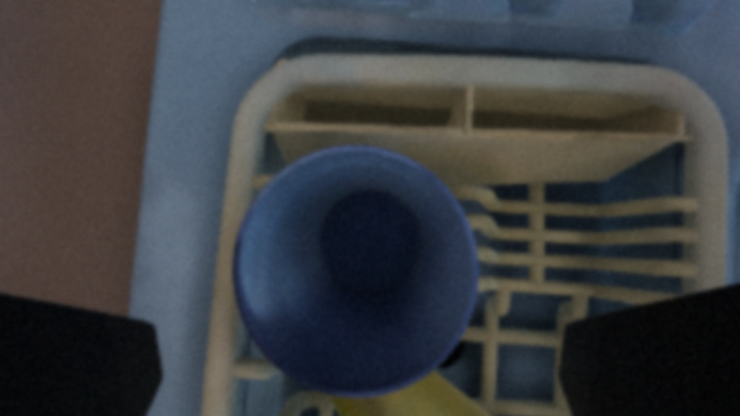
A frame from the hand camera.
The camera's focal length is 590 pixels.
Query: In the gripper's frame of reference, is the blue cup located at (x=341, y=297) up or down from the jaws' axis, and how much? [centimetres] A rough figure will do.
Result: The TCP, moving up or down in the gripper's own frame to center on the blue cup located at (x=341, y=297), needs to go 4 cm down.
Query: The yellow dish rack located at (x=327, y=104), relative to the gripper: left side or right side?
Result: Pretty sure it's left.
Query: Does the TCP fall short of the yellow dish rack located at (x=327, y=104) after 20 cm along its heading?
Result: no
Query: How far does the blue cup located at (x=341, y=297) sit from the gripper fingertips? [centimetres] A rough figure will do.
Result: Around 7 cm to the blue cup located at (x=341, y=297).
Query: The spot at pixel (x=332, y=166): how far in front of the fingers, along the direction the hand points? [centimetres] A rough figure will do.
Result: Approximately 4 cm.
